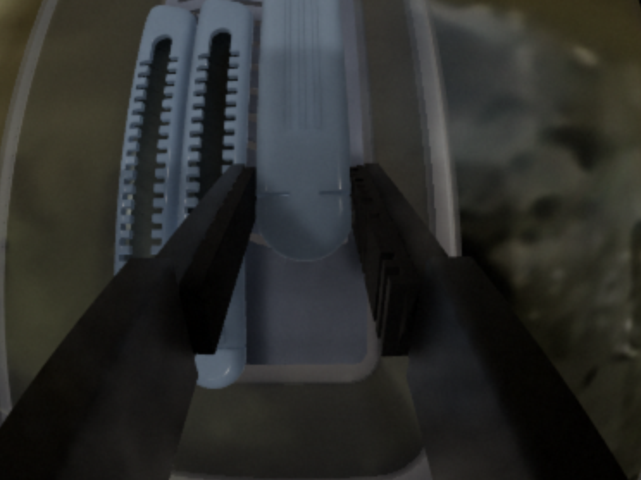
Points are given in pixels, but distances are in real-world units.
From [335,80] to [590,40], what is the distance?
17.5 centimetres

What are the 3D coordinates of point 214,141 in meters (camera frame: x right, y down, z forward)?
(-0.038, -0.036, 0.134)

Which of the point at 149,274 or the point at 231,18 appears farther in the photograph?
the point at 231,18

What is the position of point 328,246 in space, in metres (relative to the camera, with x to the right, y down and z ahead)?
(0.002, 0.002, 0.089)

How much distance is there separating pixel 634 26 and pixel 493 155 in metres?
0.163

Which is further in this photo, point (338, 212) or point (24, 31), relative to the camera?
point (24, 31)

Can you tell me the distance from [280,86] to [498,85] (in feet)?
0.374

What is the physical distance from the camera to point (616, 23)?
163mm

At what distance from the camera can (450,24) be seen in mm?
157

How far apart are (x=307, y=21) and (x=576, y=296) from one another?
15.2 cm

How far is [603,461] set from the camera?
18 millimetres

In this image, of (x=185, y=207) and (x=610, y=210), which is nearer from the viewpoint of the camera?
(x=185, y=207)

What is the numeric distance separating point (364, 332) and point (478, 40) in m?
0.141

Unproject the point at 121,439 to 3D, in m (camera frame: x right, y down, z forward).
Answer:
(-0.017, 0.017, 0.027)

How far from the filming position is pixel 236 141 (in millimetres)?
130

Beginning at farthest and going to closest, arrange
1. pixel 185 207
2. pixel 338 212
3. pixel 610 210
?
pixel 610 210, pixel 185 207, pixel 338 212

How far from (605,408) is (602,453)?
181 millimetres

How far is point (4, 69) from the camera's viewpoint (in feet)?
0.494

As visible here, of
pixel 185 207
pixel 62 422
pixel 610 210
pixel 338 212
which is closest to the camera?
pixel 62 422

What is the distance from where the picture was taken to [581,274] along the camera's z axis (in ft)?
0.477

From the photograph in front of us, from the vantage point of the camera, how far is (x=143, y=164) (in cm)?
13.3

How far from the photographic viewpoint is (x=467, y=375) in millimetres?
31

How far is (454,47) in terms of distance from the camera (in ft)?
0.509
